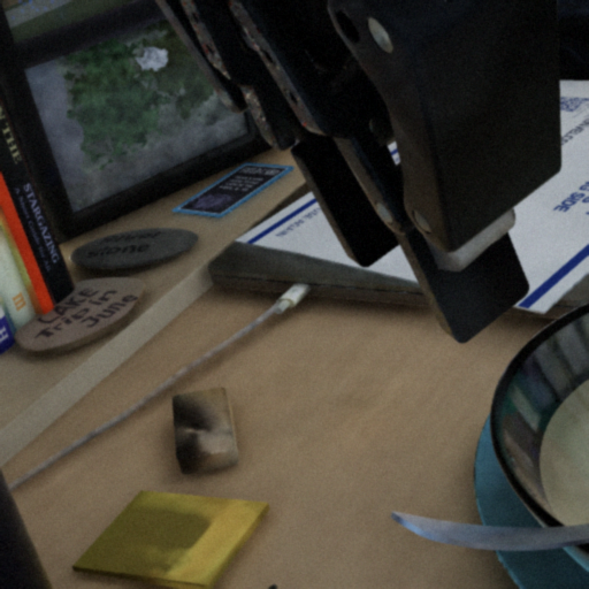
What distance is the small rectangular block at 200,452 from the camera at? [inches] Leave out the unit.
19.6
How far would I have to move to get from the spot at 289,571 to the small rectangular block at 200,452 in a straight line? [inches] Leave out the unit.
3.6
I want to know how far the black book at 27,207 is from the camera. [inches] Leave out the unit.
24.8
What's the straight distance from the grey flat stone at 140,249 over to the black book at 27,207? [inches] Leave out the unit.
3.5
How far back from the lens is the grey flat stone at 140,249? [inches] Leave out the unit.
27.3
